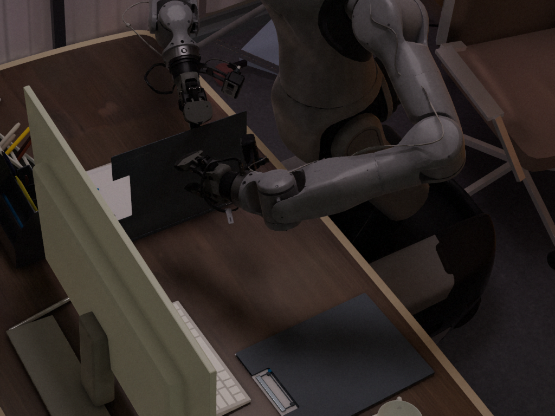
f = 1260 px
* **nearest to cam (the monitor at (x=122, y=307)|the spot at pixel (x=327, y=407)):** the monitor at (x=122, y=307)
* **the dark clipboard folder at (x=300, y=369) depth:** 253 cm
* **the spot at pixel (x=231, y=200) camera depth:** 246 cm
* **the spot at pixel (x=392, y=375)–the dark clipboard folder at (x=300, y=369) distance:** 19 cm
